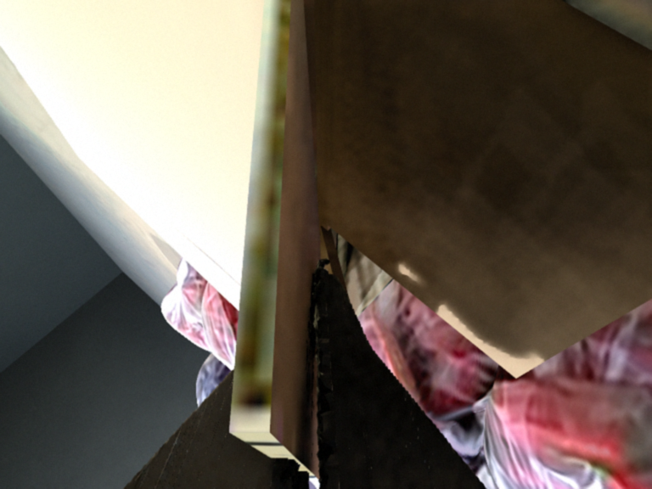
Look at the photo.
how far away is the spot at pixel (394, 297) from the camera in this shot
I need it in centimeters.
about 56.4 centimeters
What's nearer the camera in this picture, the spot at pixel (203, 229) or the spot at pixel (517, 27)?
the spot at pixel (517, 27)
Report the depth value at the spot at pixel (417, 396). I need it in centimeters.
about 50.1 centimeters
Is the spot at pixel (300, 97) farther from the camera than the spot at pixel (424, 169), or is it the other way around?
the spot at pixel (424, 169)
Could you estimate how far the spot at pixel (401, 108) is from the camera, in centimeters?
about 9.7 centimeters
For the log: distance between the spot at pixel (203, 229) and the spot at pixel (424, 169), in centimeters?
about 18.9 centimeters
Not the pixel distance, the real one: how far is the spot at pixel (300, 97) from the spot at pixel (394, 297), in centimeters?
about 50.0 centimeters
